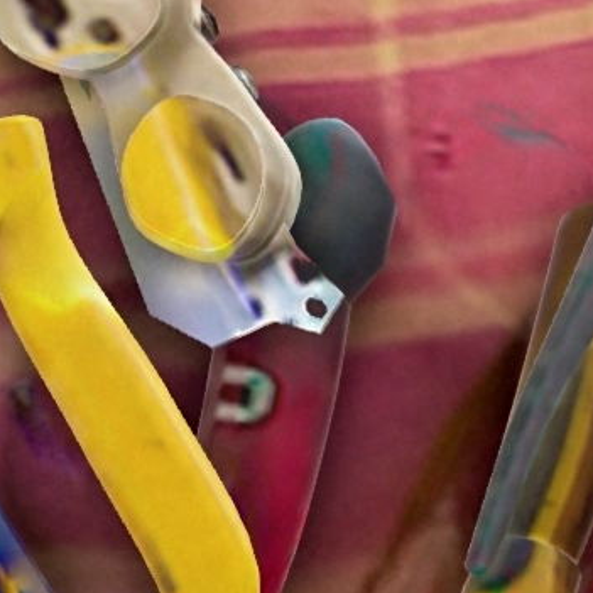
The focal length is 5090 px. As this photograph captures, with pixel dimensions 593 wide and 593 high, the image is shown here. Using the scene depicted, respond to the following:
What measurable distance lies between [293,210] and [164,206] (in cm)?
2.1

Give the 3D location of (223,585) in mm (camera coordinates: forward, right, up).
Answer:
(800, -11, -45)

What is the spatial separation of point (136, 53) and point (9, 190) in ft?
0.115

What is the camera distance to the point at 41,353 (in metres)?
0.814

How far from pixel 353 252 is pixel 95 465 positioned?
5.8cm

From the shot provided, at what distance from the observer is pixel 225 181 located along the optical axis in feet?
2.704

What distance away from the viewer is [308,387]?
2.708ft

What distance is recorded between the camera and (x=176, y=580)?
801mm

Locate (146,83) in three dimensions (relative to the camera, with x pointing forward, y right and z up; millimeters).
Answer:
(839, -25, 35)

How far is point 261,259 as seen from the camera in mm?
825

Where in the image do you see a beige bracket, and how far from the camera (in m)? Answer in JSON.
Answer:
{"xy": [225, 169], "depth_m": 0.825}

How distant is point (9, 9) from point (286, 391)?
83mm

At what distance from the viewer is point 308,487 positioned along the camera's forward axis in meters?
0.826

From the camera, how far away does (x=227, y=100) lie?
83.3 centimetres

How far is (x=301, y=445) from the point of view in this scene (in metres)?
0.824
